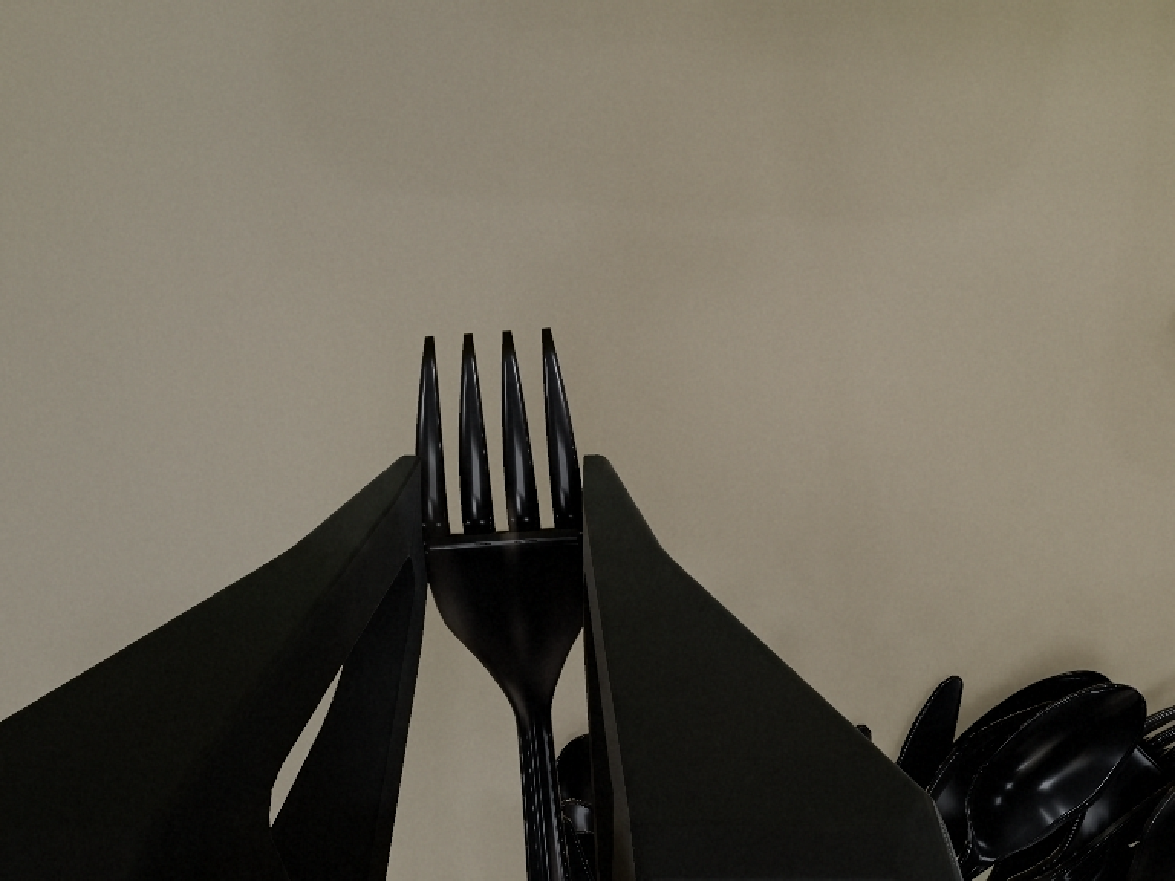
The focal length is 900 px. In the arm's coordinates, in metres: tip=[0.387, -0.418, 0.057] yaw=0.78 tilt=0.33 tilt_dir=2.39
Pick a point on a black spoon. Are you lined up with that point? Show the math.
Black spoon: pixel (1059, 753)
Going straight down, the gripper lands at: (540, 354)
Error right in the picture ≈ 0.124 m
Error up in the picture ≈ -0.092 m
Picture right, in the arm's axes = (cos(yaw), sin(yaw)) = (cos(0.78), sin(0.78)) = (0.711, 0.703)
Picture up, in the arm's axes = (-sin(yaw), cos(yaw)) = (-0.703, 0.711)
Move = error right × picture right + error up × picture up = 0.124 × (0.711, 0.703) + (-0.092) × (-0.703, 0.711) = (0.153, 0.022) m
Target = tip + move = (0.387, -0.418) + (0.153, 0.022) = (0.540, -0.396) m
Length of the move = √(0.153² + 0.022²) = 0.155 m
Lined up (within 0.02 m)? 0.155 ≥ 0.02, so no
